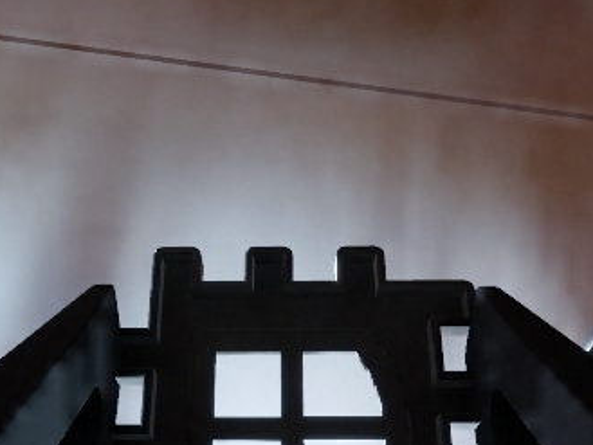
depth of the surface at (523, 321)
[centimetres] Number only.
10.1

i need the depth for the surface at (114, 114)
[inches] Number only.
5.8

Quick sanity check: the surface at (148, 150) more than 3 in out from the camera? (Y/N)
Y

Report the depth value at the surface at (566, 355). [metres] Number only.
0.091

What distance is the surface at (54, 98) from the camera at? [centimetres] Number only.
14.6

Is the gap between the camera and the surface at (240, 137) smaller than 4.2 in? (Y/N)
N

